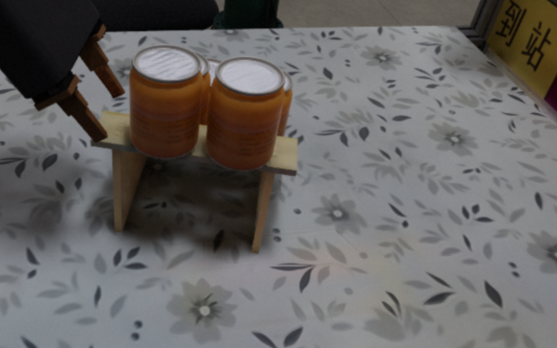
How far away does the cylindrical container seen at (252, 88) sit from the point where this was shot in centimeters? Return JSON.
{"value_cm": 53.0}
How far away does the point at (109, 303) sit from the point where this was shot in centimeters? Return JSON.
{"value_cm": 58.4}
How far away does the point at (510, 128) sit from the point where this was shot in centimeters? Return JSON.
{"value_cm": 95.6}
How far away does the point at (115, 59) sit from the point where this was shot in centimeters? Return JSON.
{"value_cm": 93.4}
How far away does the point at (335, 54) sit from the point where this was shot in centimeters? Return JSON.
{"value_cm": 104.7}
How far away does the point at (218, 194) sit from the point where this was shot in centimeters? Return JSON.
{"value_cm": 73.4}
Guess how far the point at (535, 263) is from the lens. Measure in centimeters. Return JSON.
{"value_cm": 73.3}
